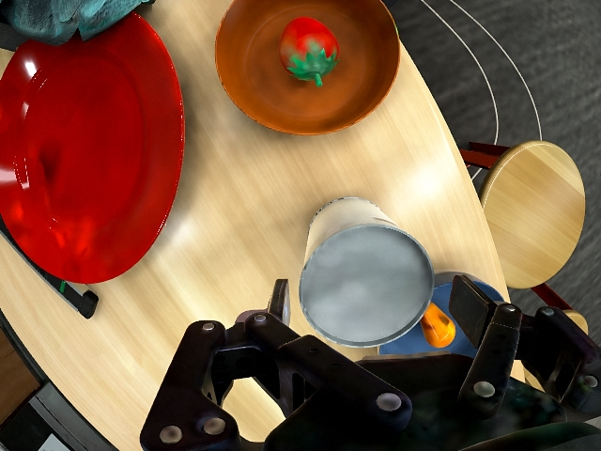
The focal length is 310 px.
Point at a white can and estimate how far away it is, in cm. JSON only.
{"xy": [370, 302], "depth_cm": 16.3}
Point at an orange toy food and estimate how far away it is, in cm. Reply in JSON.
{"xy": [434, 319], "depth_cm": 23.5}
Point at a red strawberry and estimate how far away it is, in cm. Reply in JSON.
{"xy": [300, 38], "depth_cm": 16.8}
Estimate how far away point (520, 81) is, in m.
1.024
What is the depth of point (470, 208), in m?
0.239
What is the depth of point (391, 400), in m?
0.062
